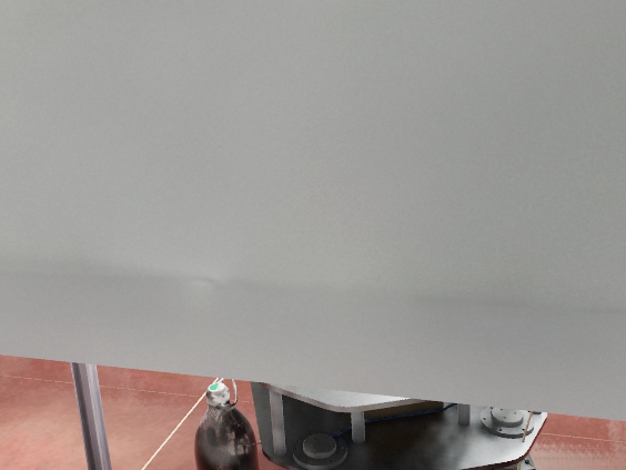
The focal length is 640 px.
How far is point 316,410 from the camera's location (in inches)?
48.40

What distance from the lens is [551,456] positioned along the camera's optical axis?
58.13 inches

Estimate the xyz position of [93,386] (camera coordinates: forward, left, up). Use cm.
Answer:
(123.7, 42.3, -29.2)

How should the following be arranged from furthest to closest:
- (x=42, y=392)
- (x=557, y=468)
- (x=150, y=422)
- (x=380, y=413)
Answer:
(x=42, y=392) > (x=150, y=422) > (x=557, y=468) > (x=380, y=413)

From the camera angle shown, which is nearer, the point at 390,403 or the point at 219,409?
the point at 390,403

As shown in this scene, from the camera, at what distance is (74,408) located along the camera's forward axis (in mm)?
1766

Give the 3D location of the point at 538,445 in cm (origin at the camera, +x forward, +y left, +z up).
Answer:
(151.6, -52.6, -48.9)

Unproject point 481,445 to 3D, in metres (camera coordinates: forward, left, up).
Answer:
(1.106, -0.286, -0.358)

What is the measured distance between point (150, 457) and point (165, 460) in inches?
1.71

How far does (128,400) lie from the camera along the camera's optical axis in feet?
5.873

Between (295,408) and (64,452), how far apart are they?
27.45 inches

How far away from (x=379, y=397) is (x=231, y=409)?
1.093 feet

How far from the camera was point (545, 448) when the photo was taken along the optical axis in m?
1.503

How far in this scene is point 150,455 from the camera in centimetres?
155.4

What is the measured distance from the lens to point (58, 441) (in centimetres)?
162.5

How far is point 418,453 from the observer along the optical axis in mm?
1092

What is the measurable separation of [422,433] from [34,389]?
1.246 meters

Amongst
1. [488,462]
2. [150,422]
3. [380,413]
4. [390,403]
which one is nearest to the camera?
[390,403]

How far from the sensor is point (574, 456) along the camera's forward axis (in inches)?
57.97

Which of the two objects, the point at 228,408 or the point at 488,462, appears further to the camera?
the point at 228,408

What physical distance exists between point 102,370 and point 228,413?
91.1 centimetres

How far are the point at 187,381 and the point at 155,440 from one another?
0.908 ft

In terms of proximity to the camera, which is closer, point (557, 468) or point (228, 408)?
point (228, 408)
